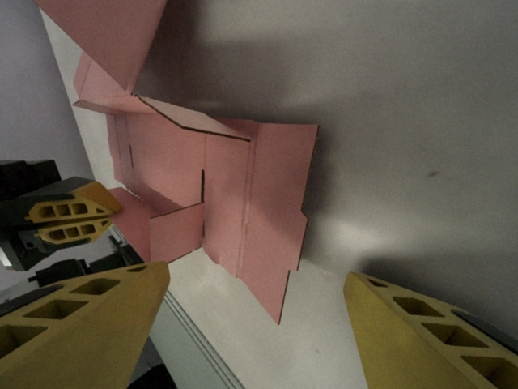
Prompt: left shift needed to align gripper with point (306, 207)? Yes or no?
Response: no

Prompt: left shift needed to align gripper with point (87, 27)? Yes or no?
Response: yes

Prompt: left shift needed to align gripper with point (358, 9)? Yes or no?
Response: no

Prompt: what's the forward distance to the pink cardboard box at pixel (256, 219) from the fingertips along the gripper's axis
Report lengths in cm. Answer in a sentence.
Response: Looking down the gripper's axis, the fingertips are behind the pink cardboard box at pixel (256, 219) by 2.0 cm.

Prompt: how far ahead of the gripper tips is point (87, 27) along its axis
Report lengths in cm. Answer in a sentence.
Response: For the fingertips to be even with point (87, 27), the arm must advance 2.8 cm.

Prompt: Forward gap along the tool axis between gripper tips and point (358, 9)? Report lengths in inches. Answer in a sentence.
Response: The approach-axis offset between the TCP and point (358, 9) is 0.7 in.

